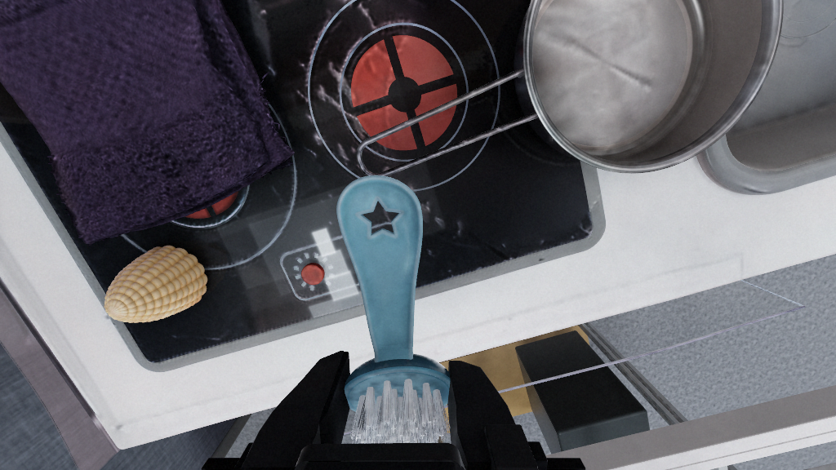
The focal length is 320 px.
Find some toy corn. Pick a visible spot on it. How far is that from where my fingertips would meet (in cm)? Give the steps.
Where the fingertips would meet: pixel (400, 381), depth ≈ 12.6 cm
Toy corn: pixel (131, 294), depth ≈ 14.4 cm
Ahead = object depth - fingertip depth = 14.4 - 12.6 = 1.8 cm
Right of the fingertips ≈ -12.1 cm
Down from the fingertips ≈ -3.0 cm
Distance = sqrt(ahead^2 + right^2 + down^2) = sqrt(1.8^2 + (-12.1)^2 + (-3.0)^2) = 12.6 cm
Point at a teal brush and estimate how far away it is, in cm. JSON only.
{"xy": [421, 385], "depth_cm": 11.5}
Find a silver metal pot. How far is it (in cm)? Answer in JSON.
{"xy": [668, 70], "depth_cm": 15.3}
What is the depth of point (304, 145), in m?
0.161
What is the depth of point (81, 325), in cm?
19.1
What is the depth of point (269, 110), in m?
0.157
